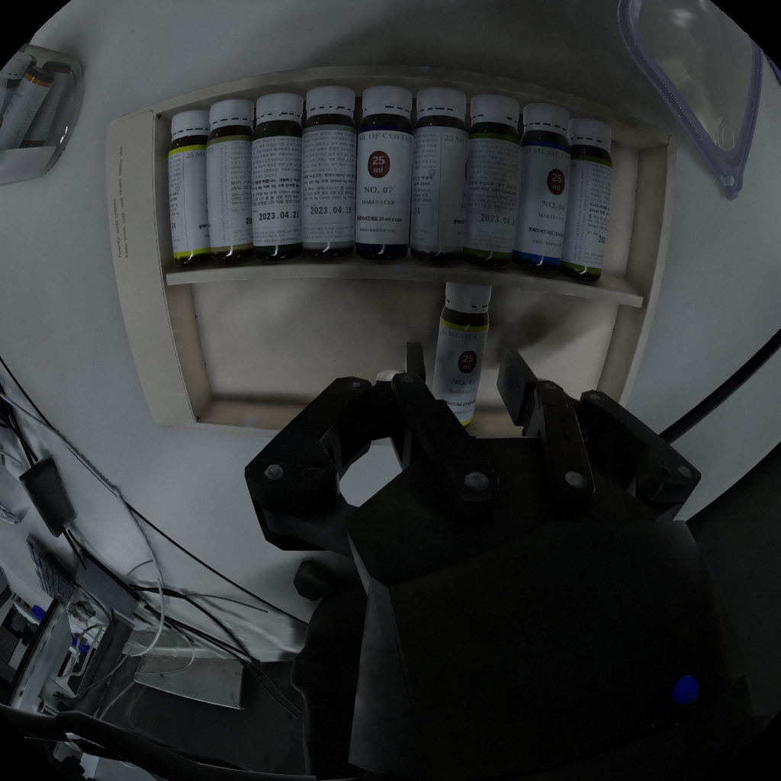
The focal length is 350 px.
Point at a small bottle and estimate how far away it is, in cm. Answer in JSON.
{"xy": [470, 332], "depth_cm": 15.4}
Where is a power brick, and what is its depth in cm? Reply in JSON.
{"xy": [44, 473], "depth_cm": 24.3}
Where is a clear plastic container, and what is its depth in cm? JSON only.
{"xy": [711, 162], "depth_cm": 10.3}
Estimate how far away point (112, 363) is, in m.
0.20
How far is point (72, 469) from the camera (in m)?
0.26
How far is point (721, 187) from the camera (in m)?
0.12
